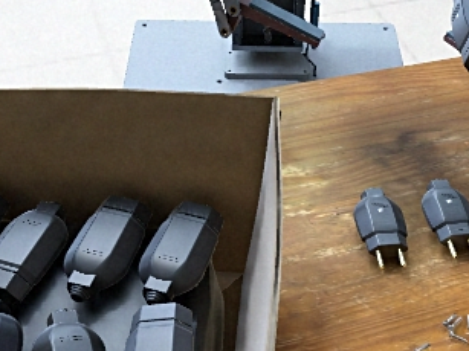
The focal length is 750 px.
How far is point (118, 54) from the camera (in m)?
2.174
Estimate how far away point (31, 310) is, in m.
0.516
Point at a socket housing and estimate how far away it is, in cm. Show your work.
Pixel: (20, 247)
Endpoints: (0, 236), (47, 270)
Size in the image = √((47 - 0)² + (270 - 236)²) = 58 px
Real size ≈ 4.3 cm
Distance = focal length × real size / size in the image = 750 × 4.3 / 58 = 55.6 cm
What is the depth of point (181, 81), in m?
1.469
